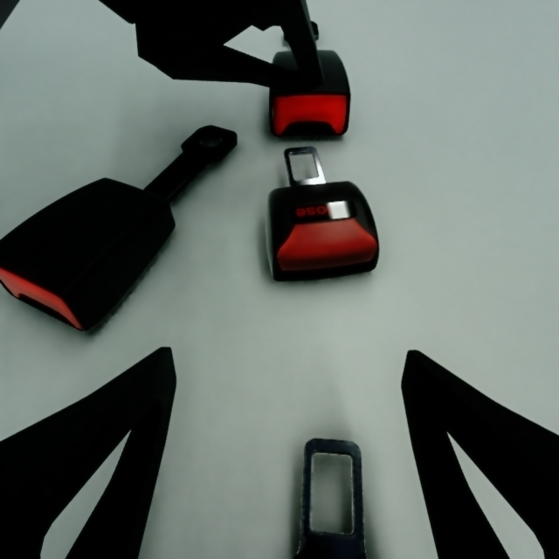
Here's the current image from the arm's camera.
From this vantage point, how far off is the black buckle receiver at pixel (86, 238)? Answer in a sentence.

It's roughly 17.3 centimeters from the lens.

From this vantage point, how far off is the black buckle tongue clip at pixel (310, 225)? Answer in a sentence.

It's roughly 17.8 centimeters from the lens.

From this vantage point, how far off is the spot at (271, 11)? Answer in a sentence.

It's roughly 14.3 centimeters from the lens.

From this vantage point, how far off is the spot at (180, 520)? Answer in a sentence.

It's roughly 14.1 centimeters from the lens.

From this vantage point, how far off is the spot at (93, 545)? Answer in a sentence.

It's roughly 8.7 centimeters from the lens.

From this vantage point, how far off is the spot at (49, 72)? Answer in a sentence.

It's roughly 31.9 centimeters from the lens.

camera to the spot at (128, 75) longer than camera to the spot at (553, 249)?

Yes.

